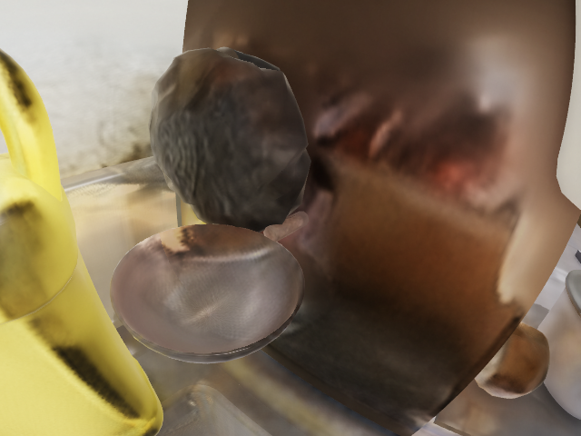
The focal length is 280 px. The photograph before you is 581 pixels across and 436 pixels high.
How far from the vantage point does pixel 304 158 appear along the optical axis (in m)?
0.144

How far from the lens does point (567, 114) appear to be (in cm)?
6.9

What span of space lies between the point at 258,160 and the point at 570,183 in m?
0.136

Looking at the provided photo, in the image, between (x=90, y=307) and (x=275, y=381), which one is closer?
(x=90, y=307)

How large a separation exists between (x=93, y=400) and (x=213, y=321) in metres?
0.077

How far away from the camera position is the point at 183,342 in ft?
0.361

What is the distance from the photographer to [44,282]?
0.060 m

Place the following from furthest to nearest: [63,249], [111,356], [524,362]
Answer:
[524,362] → [111,356] → [63,249]

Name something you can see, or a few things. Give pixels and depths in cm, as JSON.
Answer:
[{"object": "dark grey disc", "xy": [201, 147], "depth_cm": 14.3}, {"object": "small shallow utensil", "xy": [219, 311], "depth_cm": 13.8}]

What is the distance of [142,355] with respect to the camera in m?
0.197

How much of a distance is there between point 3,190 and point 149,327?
0.085 meters

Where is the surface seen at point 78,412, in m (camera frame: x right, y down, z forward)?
(-0.103, 0.095, 0.082)

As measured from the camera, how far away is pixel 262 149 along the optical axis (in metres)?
0.127

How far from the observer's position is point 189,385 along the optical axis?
0.183 metres

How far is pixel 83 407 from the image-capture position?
0.276 ft

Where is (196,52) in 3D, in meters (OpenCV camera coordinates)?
(-0.058, -0.102, 0.143)

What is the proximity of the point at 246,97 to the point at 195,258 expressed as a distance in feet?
0.312
